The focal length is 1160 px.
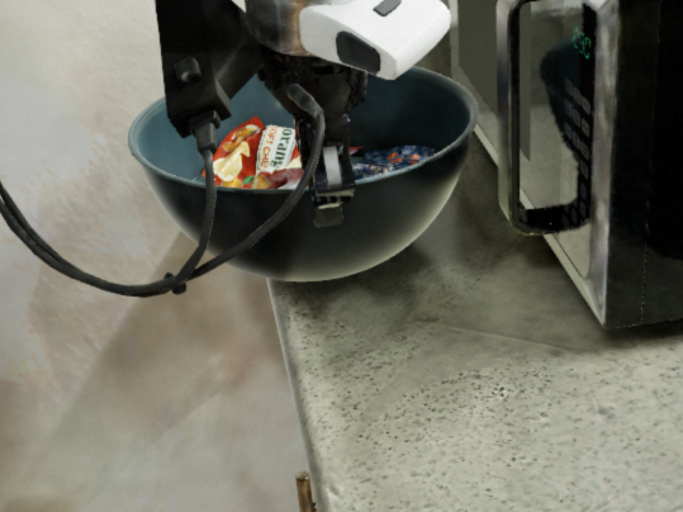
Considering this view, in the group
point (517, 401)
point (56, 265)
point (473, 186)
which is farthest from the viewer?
point (473, 186)

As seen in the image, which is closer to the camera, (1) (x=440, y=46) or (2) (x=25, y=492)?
(1) (x=440, y=46)

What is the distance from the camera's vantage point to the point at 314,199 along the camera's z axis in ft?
2.635

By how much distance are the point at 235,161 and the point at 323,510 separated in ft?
1.344

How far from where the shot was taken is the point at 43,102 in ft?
4.035

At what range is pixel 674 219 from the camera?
0.815 metres

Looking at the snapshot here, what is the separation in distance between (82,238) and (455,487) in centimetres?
69.6

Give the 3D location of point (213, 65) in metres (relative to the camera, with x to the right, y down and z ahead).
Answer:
(-0.078, -0.117, 0.711)

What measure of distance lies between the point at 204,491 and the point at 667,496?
897 millimetres

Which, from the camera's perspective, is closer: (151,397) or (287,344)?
(287,344)

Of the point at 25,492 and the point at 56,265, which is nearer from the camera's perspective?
the point at 56,265

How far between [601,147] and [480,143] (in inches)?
16.89

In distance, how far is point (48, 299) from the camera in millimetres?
1346

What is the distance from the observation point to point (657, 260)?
2.719 ft

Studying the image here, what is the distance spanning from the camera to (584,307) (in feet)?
3.027

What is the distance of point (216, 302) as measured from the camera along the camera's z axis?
138.2 centimetres

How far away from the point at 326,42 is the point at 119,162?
61.7 centimetres

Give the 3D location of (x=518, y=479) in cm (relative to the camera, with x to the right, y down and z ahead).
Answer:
(11.5, 14.6, 74.9)

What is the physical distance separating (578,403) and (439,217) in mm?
309

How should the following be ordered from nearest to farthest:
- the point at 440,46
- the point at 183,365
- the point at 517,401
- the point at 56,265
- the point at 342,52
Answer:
the point at 342,52 → the point at 56,265 → the point at 517,401 → the point at 440,46 → the point at 183,365

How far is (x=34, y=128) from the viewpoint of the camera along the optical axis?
124.3cm

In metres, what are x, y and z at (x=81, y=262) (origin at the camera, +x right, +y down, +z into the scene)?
(-0.297, 0.008, 1.329)

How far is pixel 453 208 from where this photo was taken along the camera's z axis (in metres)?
1.092
